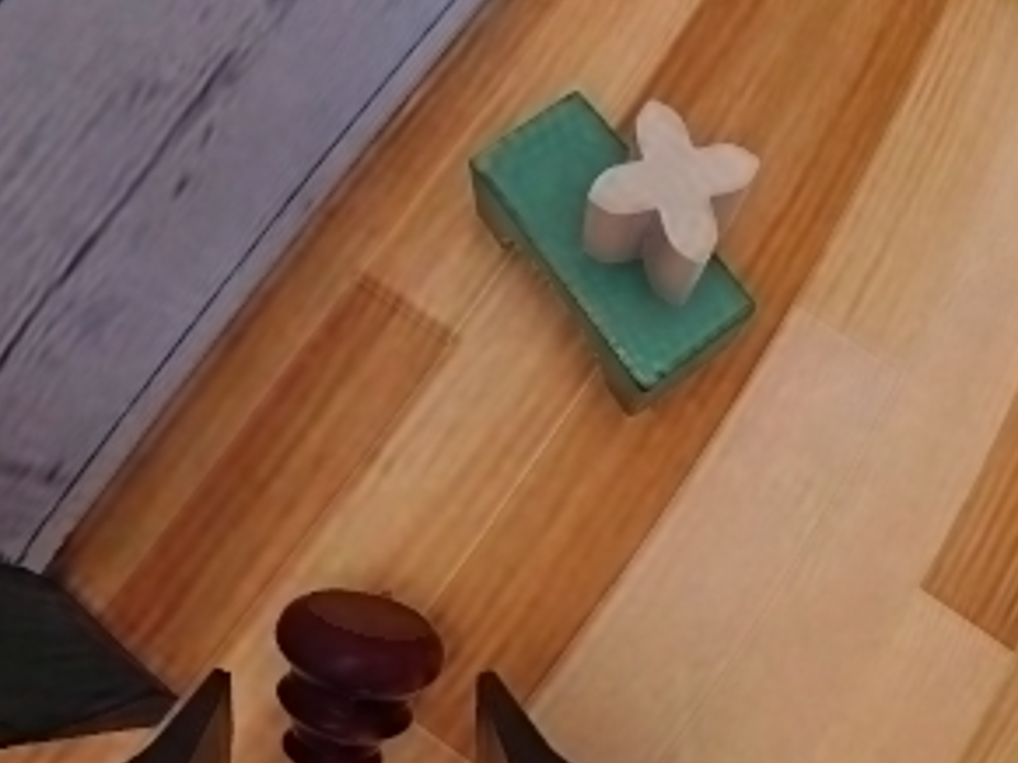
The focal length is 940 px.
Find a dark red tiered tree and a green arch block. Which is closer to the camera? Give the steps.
Dark red tiered tree: at (341, 698), depth ~ 16.5 cm
Green arch block: at (571, 138), depth ~ 19.4 cm
Depths: 16.5 < 19.4
Closer: dark red tiered tree
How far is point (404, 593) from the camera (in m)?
0.196
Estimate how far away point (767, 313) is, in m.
0.203
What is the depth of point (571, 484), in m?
0.198
